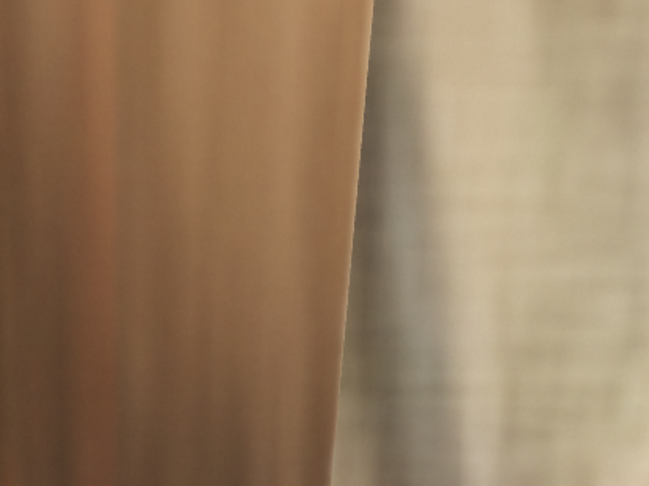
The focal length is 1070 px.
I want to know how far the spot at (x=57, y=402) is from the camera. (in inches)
About 4.0 inches.
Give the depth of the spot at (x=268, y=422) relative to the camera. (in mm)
It's 104 millimetres away.
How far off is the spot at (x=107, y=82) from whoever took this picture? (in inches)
3.8 inches, roughly.
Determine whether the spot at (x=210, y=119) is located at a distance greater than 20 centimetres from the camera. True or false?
False.
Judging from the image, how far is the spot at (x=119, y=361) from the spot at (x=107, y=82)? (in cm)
About 2.6 centimetres, straight-line.
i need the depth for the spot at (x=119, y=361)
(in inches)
Estimated at 4.0 inches.
